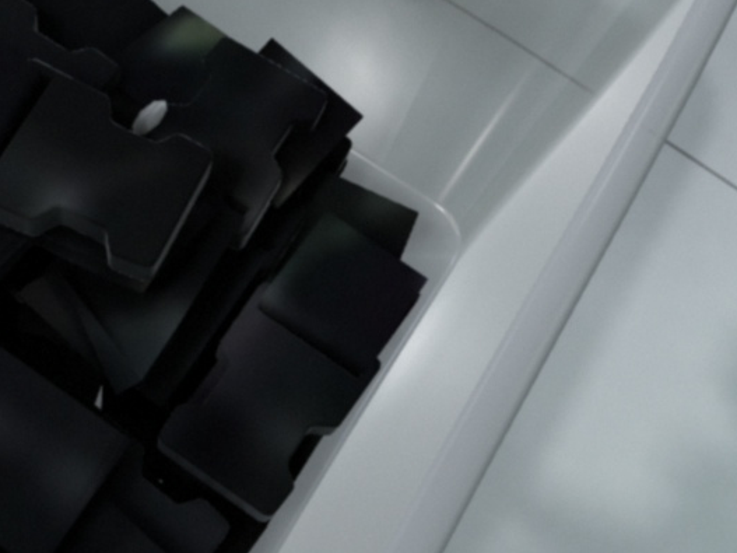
How far is point (206, 423) from me, looking through this camera? (Unit: meters) Tell me briefly.
Depth: 0.301 meters.
how much further is point (353, 189) than point (102, 258) from the cam
(Unit: meters) Tell me briefly.
Depth difference is 0.065 meters.
Distance of point (206, 423) relative to point (186, 294)? (Unit: meters) Tell me briefly.
About 0.039 meters, straight-line.
